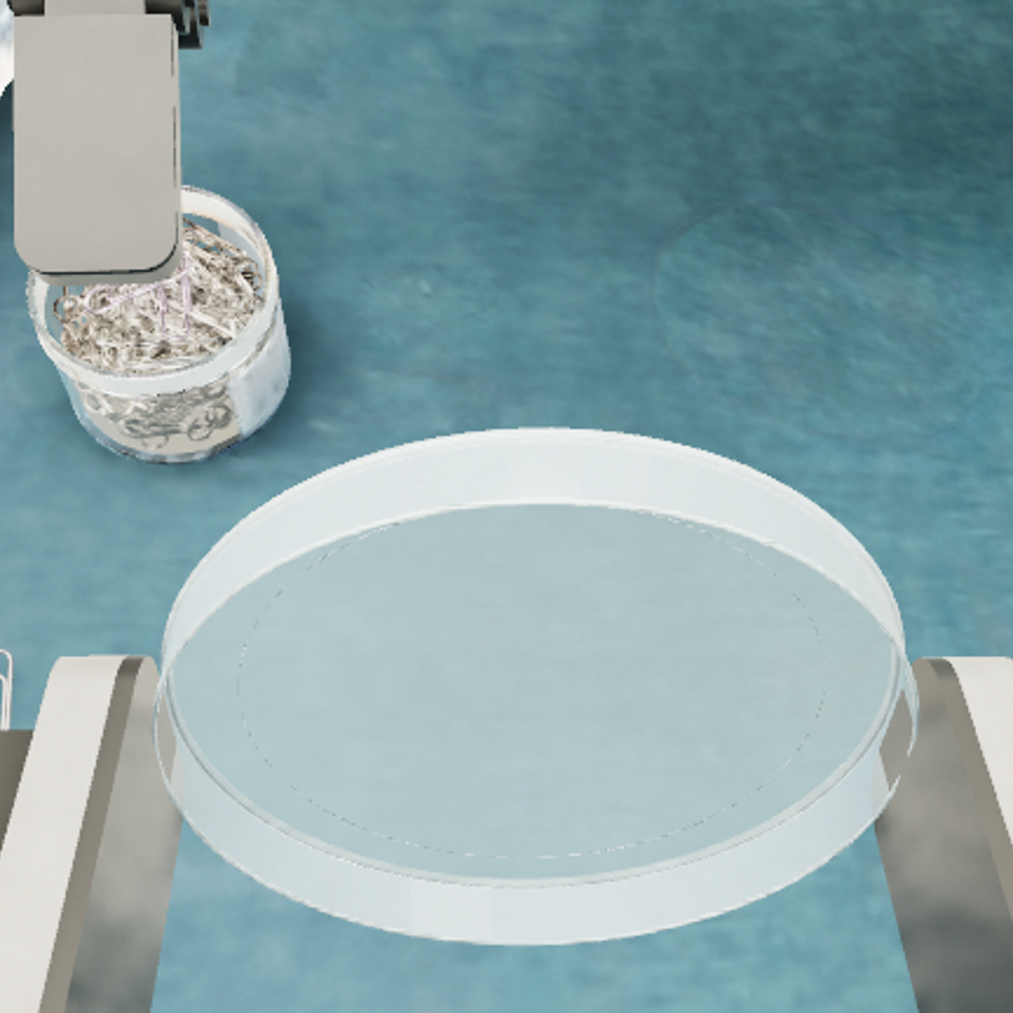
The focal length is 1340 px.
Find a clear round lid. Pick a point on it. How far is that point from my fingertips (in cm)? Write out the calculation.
Where the fingertips would meet: at (531, 740), depth ≈ 11.0 cm
Clear round lid: at (498, 674), depth ≈ 11.0 cm
Ahead = object depth − fingertip depth = 11.0 − 11.0 = 0.0 cm
Right of the fingertips ≈ -0.3 cm
Down from the fingertips ≈ -0.5 cm
Distance = √(ahead² + right² + down²) = √(0.0² + (-0.3)² + (-0.5)²) = 0.6 cm
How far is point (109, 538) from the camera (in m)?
0.33
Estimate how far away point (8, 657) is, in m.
0.31
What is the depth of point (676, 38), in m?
0.41
